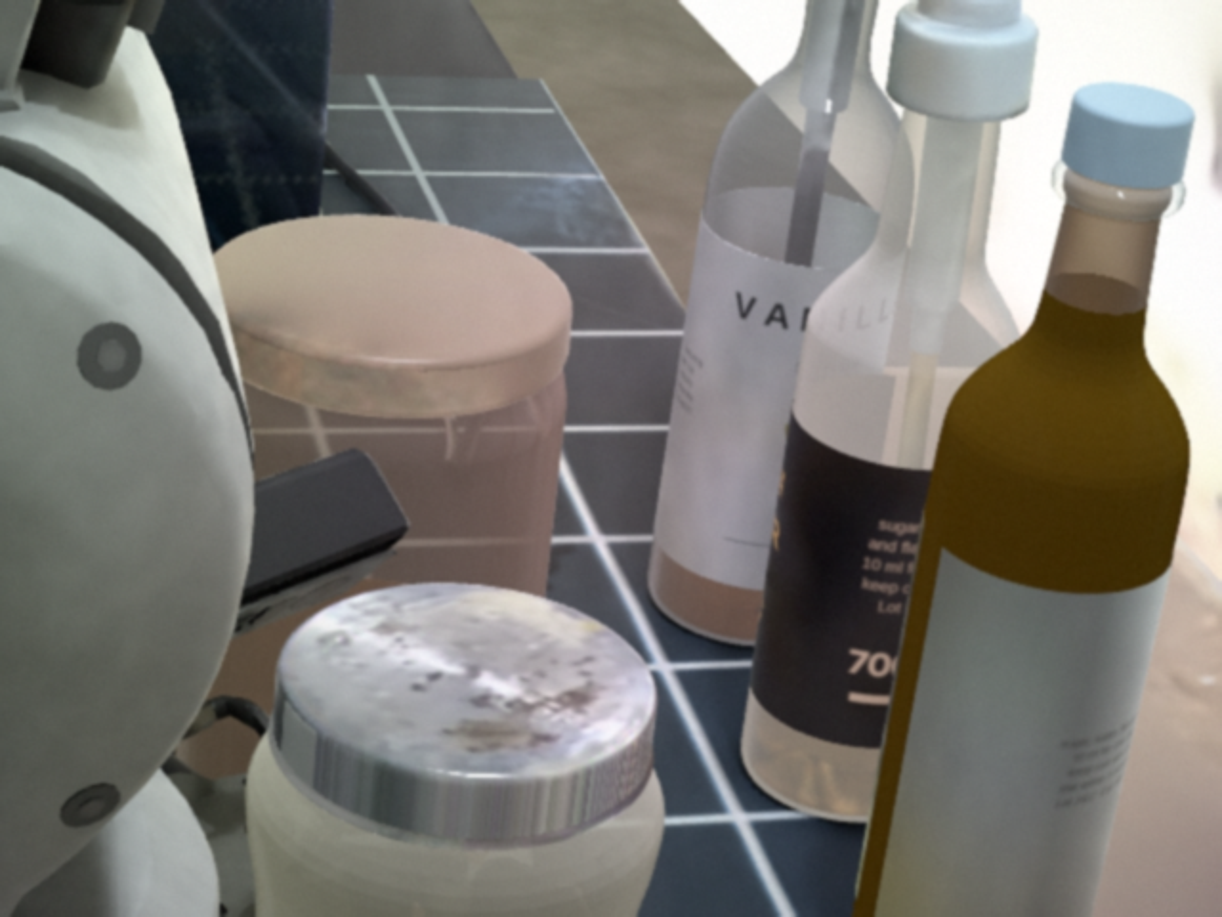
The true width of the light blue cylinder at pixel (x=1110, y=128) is 3.3 centimeters.
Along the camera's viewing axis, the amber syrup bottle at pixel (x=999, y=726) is 80.6 centimeters out.
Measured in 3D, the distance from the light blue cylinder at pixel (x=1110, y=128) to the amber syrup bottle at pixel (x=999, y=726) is 17.7 centimeters.
